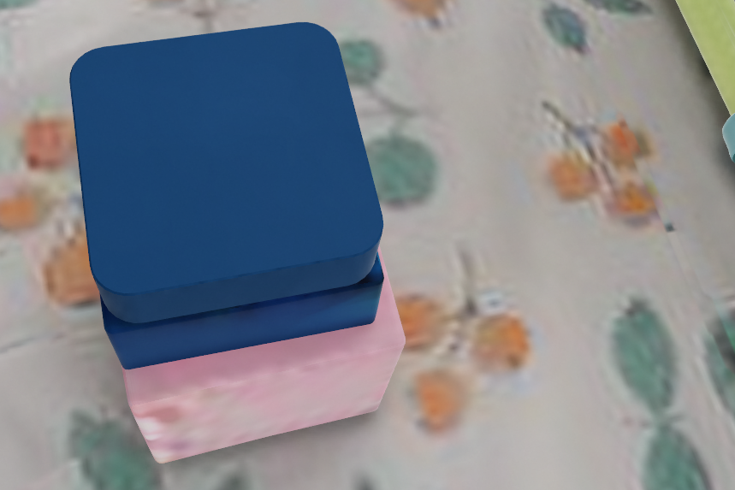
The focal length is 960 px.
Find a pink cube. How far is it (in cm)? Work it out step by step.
Location: (296, 372)
Endpoints: (143, 437), (399, 317)
Size in pixels = √((399 − 143)² + (437 − 317)²) = 283 px
Actual size ≈ 7.6 cm
Depth = focal length × actual size ÷ size in pixels = 960 × 7.6 ÷ 283 = 25.8 cm
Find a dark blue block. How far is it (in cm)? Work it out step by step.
Location: (229, 163)
Endpoints: (197, 35), (255, 345)
Size in pixels = √((255 − 197)² + (345 − 35)²) = 315 px
Actual size ≈ 7.5 cm
Depth = focal length × actual size ÷ size in pixels = 960 × 7.5 ÷ 315 = 22.9 cm
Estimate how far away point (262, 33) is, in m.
0.227
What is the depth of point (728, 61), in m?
0.357
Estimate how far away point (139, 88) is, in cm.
21.7
